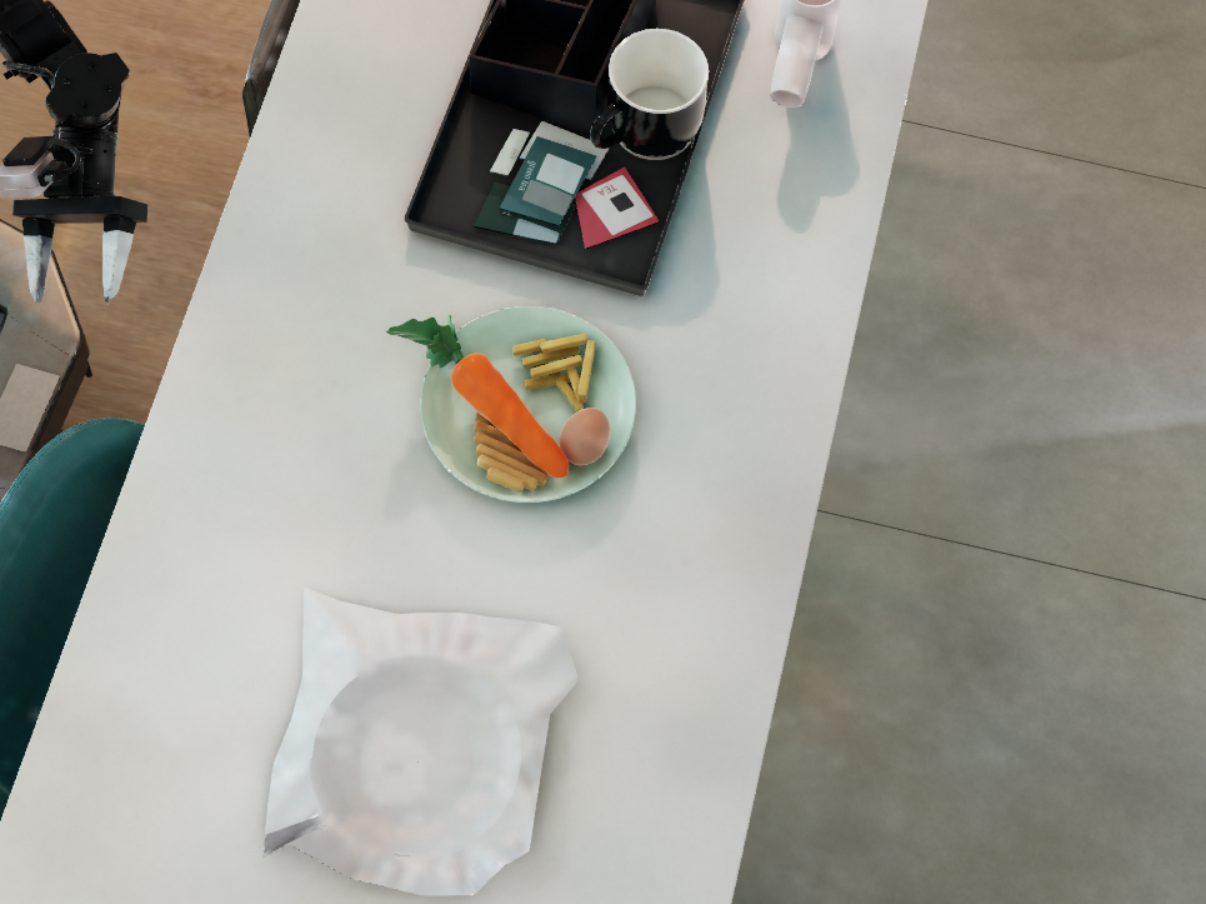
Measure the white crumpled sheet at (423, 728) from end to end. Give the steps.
Real size ≈ 23.8 cm
Endpoints: (396, 888), (444, 612)
Apparent size = √((444 - 396)² + (888 - 612)²) = 280 px
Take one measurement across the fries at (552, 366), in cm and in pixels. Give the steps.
Real size ≈ 6.6 cm
Endpoints: (521, 361), (590, 374)
Apparent size = √((590 - 521)² + (374 - 361)²) = 70 px
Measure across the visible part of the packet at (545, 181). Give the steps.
Real size ≈ 6.0 cm
Endpoints: (520, 168), (574, 196)
Apparent size = √((574 - 520)² + (196 - 168)²) = 61 px
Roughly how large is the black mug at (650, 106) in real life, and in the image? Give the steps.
Real size ≈ 12.4 cm
Endpoints: (637, 156), (672, 31)
Apparent size = √((672 - 637)² + (156 - 31)²) = 130 px
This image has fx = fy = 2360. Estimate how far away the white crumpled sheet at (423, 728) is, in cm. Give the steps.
Depth = focal length · real size / apparent size = 2360 · 23.8 / 280 = 200.6 cm
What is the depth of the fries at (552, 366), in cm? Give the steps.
Depth = focal length · real size / apparent size = 2360 · 6.6 / 70 = 222.5 cm
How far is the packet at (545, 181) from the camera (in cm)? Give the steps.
Depth = focal length · real size / apparent size = 2360 · 6.0 / 61 = 232.1 cm
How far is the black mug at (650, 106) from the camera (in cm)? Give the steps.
Depth = focal length · real size / apparent size = 2360 · 12.4 / 130 = 225.1 cm
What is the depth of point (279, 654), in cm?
203.4
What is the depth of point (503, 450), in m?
2.108
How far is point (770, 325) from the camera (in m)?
2.206
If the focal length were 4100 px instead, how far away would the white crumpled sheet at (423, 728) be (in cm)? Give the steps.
Depth = focal length · real size / apparent size = 4100 · 23.8 / 280 = 348.5 cm
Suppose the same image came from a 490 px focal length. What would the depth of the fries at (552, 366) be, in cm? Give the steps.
Depth = focal length · real size / apparent size = 490 · 6.6 / 70 = 46.2 cm
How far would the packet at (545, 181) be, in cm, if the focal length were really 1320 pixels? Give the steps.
Depth = focal length · real size / apparent size = 1320 · 6.0 / 61 = 129.8 cm
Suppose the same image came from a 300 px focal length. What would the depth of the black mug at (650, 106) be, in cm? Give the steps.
Depth = focal length · real size / apparent size = 300 · 12.4 / 130 = 28.6 cm
